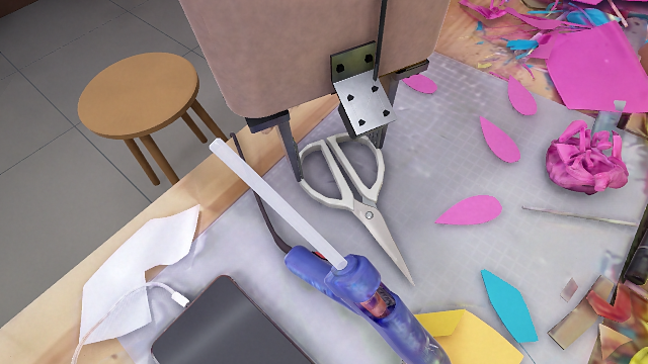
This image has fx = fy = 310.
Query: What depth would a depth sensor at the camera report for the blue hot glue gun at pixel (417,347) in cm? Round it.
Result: ~18 cm.
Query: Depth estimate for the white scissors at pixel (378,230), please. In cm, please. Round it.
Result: ~27 cm.
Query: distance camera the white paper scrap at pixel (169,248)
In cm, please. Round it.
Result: ~28 cm.
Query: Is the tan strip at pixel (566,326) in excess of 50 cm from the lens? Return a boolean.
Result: False
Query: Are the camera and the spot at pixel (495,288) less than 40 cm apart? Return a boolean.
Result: True
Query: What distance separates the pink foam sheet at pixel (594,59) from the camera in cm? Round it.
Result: ~37 cm.
